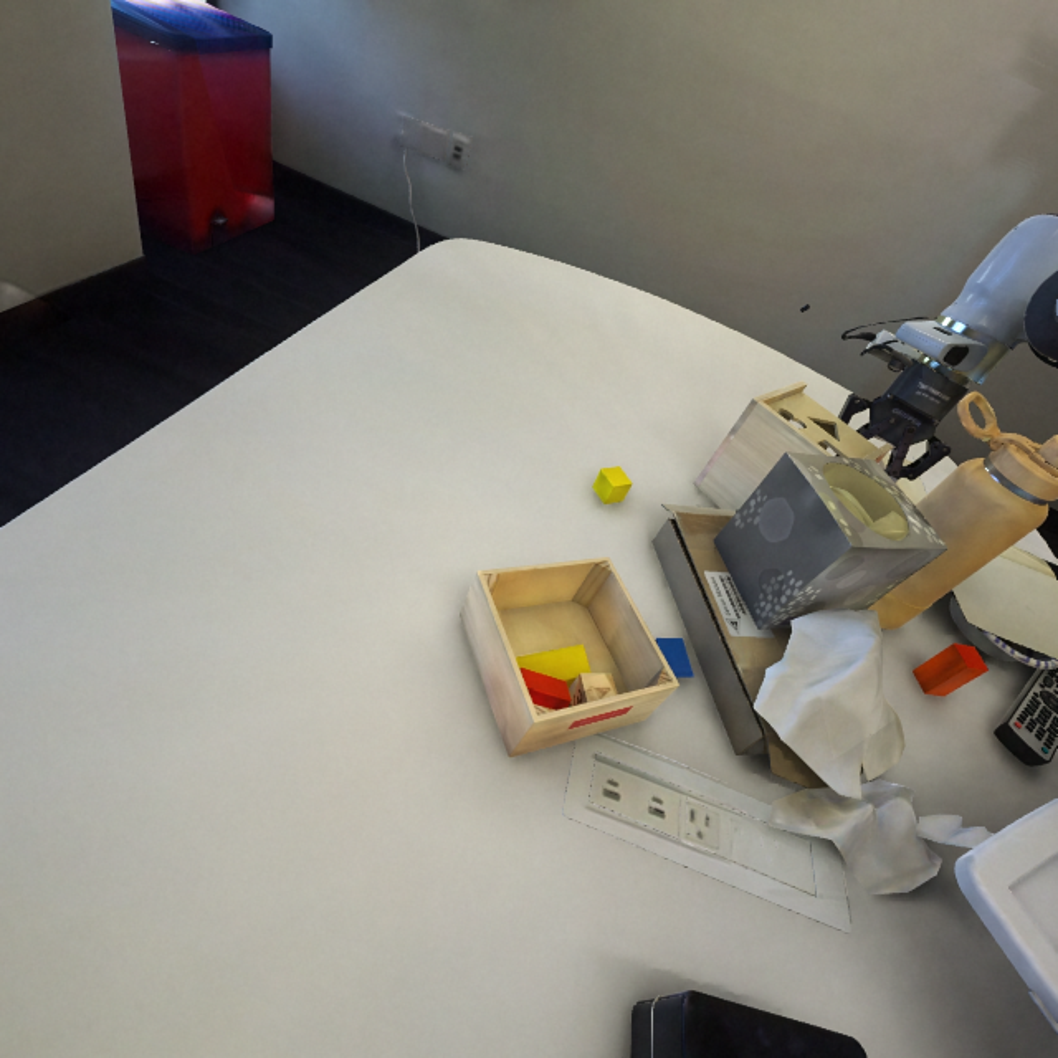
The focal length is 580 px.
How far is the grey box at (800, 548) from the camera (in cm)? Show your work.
True size ~ 17.0 cm
Edge pixels: (740, 593), (893, 481)
Apparent size = sqrt((893 - 740)**2 + (593 - 481)**2) = 190 px
Distance = focal length * true size / apparent size = 580 * 17.0 / 190 = 51.9 cm
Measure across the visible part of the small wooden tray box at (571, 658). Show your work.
True size ~ 14.3 cm
Edge pixels: (539, 564), (597, 732)
Apparent size = sqrt((597 - 539)**2 + (732 - 564)**2) = 178 px
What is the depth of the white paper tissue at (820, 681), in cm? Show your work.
True size ~ 14.7 cm
Edge pixels: (806, 615), (845, 796)
Apparent size = sqrt((845 - 806)**2 + (796 - 615)**2) = 185 px
Distance = focal length * true size / apparent size = 580 * 14.7 / 185 = 46.1 cm
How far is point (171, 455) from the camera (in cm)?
53.1
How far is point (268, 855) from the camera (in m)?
0.351
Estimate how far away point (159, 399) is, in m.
1.600
